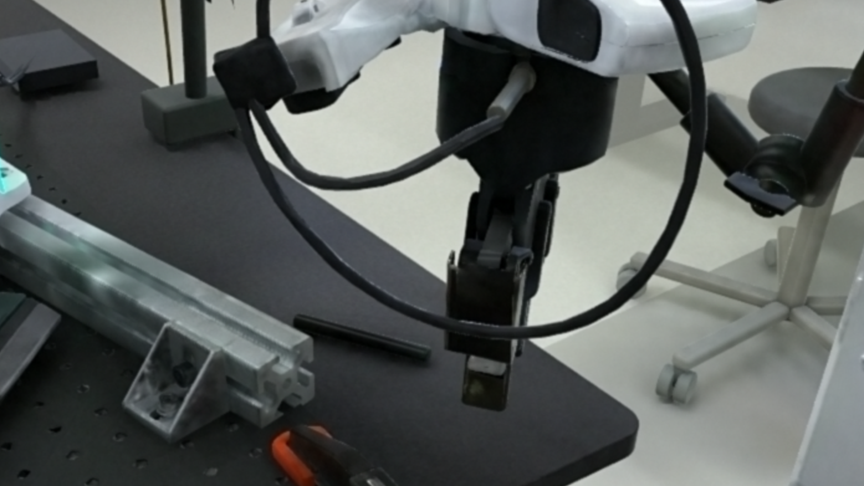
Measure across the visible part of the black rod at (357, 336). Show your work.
Actual size ≈ 8.9 cm
Edge pixels: (293, 319), (431, 356)
Size in pixels = sqrt((431 - 293)^2 + (356 - 319)^2) = 143 px
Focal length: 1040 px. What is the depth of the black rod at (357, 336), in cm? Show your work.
Distance from the camera = focal length * actual size / size in pixels = 1040 * 8.9 / 143 = 64.7 cm
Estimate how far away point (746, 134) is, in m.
0.521
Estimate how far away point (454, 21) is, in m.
0.400
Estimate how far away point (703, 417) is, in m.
1.791
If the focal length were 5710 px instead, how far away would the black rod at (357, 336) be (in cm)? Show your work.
Distance from the camera = focal length * actual size / size in pixels = 5710 * 8.9 / 143 = 355.4 cm
